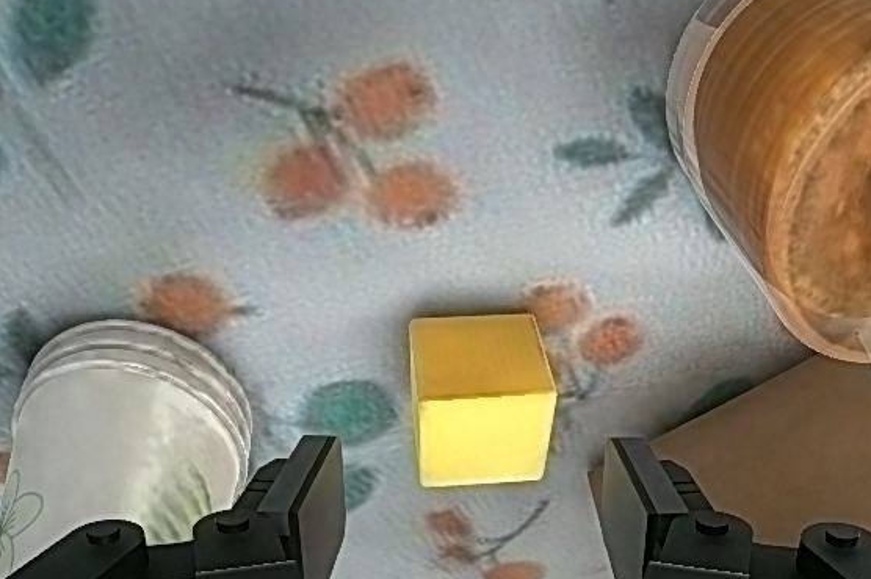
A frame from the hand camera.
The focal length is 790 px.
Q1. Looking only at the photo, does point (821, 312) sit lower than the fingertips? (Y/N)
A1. N.

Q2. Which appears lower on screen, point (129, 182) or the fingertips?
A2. The fingertips.

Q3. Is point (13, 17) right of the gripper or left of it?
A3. left

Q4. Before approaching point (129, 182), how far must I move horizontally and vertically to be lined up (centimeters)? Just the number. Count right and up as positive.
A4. -8.8, 5.9

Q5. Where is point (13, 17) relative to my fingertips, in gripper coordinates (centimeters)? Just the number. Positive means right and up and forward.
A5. -10.8, 10.1, 2.8

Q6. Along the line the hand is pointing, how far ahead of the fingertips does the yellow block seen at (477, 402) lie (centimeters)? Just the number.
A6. 5.2

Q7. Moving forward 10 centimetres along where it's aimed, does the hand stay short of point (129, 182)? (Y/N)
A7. N.

